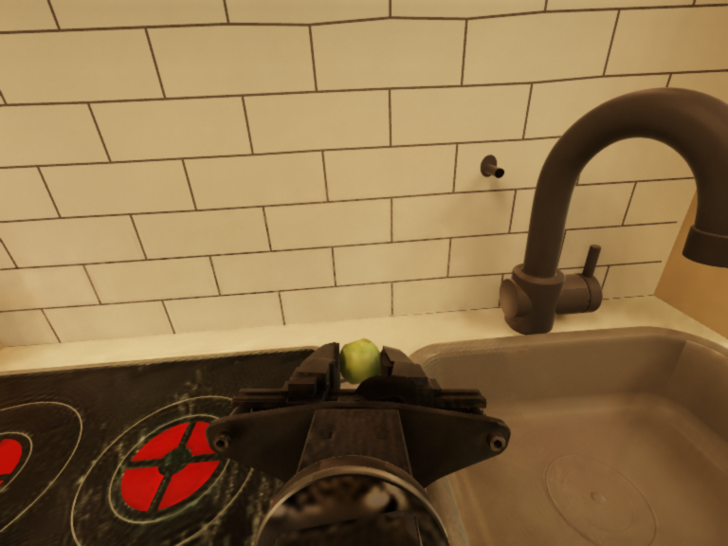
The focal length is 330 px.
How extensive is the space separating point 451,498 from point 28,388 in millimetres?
296

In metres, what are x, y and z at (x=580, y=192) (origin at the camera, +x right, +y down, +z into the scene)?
(0.175, -0.065, 0.264)

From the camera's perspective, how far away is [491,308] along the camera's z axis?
308 mm

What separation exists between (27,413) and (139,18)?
260 mm

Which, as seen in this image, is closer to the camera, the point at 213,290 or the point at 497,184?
the point at 497,184

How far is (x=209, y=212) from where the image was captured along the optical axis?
0.819ft

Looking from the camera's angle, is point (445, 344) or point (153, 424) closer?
point (153, 424)

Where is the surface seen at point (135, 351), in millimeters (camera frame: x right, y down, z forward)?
(-192, 66, 275)

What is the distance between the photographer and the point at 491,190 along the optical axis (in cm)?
25.7

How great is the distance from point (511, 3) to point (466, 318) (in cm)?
22.9

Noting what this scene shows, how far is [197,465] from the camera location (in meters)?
0.178

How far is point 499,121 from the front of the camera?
236 mm

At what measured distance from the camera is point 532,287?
9.81 inches

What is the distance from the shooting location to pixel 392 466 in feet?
0.231

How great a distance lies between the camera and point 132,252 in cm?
25.9

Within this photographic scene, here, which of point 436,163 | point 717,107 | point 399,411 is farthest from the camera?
point 436,163

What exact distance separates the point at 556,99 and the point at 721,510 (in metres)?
0.288

